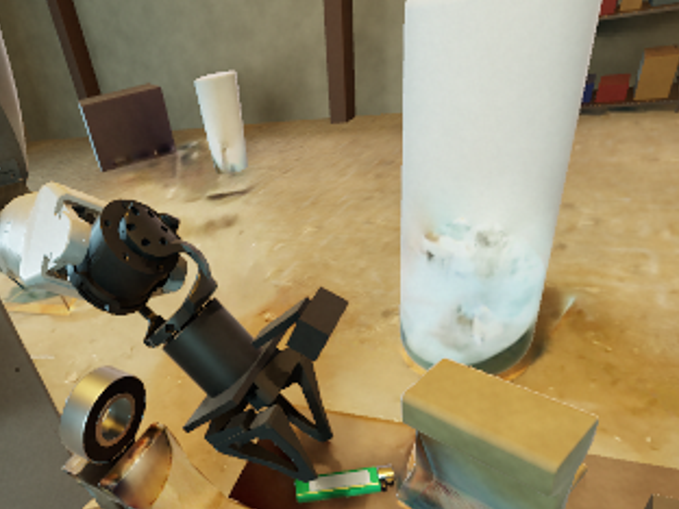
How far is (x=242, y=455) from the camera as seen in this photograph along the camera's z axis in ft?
1.134

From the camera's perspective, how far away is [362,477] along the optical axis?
38.7cm

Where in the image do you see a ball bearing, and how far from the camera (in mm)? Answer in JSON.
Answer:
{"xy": [96, 438], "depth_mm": 274}

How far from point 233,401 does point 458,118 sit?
1397 mm

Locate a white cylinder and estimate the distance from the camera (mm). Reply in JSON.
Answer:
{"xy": [495, 103], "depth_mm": 1552}

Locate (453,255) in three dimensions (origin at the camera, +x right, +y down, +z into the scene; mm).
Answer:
(326, 45, 1735)

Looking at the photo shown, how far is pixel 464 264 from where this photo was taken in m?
1.734

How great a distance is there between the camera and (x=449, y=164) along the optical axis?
1.643m

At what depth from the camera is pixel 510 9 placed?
1474 mm

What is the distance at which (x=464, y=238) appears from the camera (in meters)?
1.703

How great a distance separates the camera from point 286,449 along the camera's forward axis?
33.5cm

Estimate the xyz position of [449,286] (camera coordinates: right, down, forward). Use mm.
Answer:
(329, 144, 1779)

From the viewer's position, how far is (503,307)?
1796mm

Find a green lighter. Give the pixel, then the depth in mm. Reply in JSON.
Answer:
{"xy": [364, 483], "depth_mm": 381}
